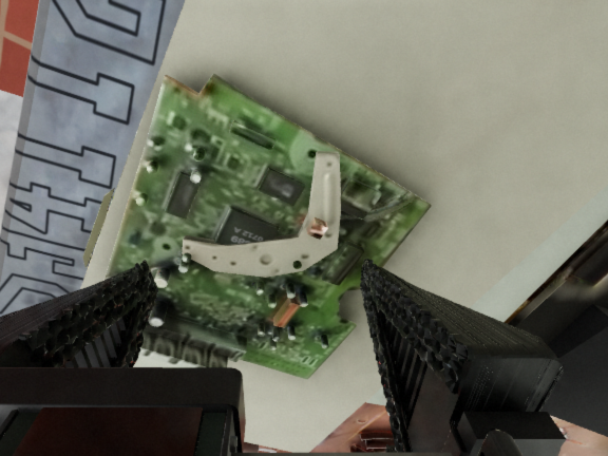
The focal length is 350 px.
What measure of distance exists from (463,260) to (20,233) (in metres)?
0.279

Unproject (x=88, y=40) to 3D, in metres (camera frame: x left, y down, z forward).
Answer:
(0.110, -0.095, 0.169)

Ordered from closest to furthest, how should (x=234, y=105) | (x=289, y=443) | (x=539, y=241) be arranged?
(x=234, y=105) → (x=539, y=241) → (x=289, y=443)

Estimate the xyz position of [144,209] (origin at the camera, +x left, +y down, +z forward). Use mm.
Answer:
(74, -9, 156)

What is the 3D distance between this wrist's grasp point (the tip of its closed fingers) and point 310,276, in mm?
45

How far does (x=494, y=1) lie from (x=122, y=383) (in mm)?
180

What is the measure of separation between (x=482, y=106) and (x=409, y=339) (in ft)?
0.389

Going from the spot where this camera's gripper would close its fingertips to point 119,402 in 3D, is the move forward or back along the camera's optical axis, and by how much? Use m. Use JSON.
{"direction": "back", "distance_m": 0.090}

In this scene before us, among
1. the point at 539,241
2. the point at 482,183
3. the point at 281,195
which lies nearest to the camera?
the point at 281,195

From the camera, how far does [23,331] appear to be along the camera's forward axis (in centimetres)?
7.6

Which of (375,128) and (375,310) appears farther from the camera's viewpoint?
(375,128)

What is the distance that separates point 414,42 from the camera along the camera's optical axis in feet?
0.483

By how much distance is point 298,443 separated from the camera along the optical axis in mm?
302

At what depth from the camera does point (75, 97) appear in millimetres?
181

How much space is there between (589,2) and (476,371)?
16.1cm

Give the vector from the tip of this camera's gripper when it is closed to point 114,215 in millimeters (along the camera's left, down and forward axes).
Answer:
(75, -27, 16)

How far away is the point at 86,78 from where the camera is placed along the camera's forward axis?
6.99 inches

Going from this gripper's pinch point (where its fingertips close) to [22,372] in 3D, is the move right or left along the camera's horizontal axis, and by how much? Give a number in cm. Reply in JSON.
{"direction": "left", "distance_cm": 3.6}

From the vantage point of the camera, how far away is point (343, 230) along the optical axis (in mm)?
176

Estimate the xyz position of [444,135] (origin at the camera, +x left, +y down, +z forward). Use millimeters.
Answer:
(-66, -44, 171)

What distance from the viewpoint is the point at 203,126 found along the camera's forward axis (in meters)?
0.140

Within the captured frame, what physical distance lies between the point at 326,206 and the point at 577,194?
5.57 inches

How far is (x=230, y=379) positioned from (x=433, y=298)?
6.7 cm

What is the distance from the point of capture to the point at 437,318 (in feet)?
0.303

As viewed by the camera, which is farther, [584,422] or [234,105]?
[584,422]

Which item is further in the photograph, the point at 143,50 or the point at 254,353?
the point at 254,353

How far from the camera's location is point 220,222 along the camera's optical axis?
0.541 ft
